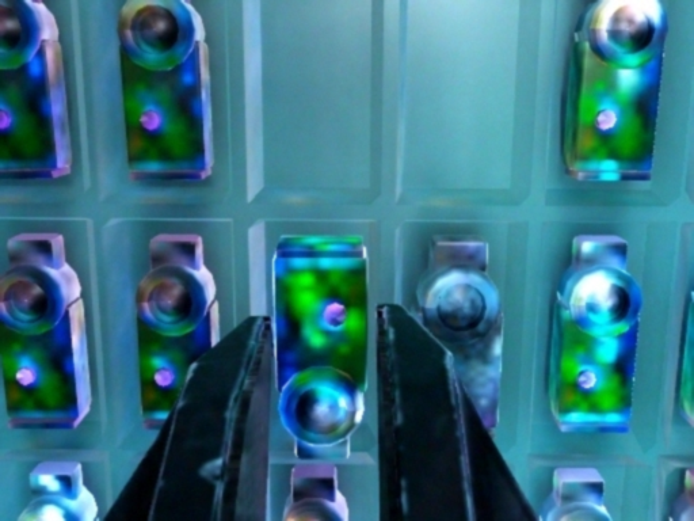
I need to know if the optical module near [331, 327] is closer than 0.04 metres to the camera.
[A] No [B] Yes
[A]
What depth would a depth sensor at the camera report for point [193, 10]?
[A] 0.121 metres [B] 0.072 metres [C] 0.043 metres
[A]
Need depth of point [25, 83] from the camera.
[A] 0.474 metres [B] 0.238 metres [C] 0.942 metres [D] 0.120 metres
[D]
